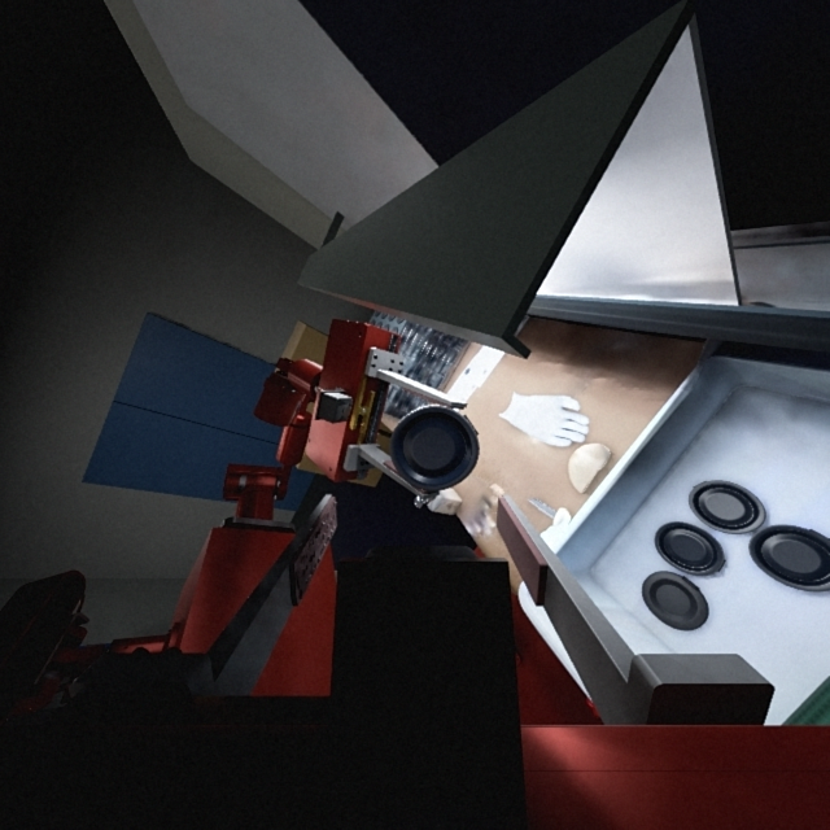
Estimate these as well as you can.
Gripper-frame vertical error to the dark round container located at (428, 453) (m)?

0.017 metres up

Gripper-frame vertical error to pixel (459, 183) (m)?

0.174 metres up

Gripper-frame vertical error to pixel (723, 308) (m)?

0.114 metres up

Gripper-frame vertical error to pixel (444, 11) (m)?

0.393 metres up

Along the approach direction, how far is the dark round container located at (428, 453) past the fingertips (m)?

0.053 metres

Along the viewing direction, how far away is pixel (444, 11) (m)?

0.241 metres

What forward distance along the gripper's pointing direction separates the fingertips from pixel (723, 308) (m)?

0.008 metres

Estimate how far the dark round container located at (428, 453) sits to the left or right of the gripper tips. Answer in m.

0.009 metres right

